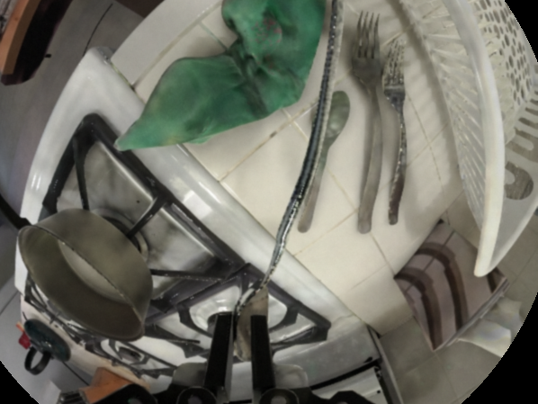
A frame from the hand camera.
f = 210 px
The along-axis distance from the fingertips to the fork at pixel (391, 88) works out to 9.6 cm.
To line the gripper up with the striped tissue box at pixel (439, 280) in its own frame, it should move 22.7 cm to the right and 6.7 cm down.
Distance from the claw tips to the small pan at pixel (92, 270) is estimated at 23.1 cm.
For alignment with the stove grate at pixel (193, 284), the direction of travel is left.
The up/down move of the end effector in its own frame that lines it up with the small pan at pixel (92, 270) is 7.0 cm down.
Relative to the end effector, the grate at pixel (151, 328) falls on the left.
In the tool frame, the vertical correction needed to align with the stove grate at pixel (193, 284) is 9.0 cm down.
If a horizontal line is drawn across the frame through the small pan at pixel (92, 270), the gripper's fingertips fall below it.
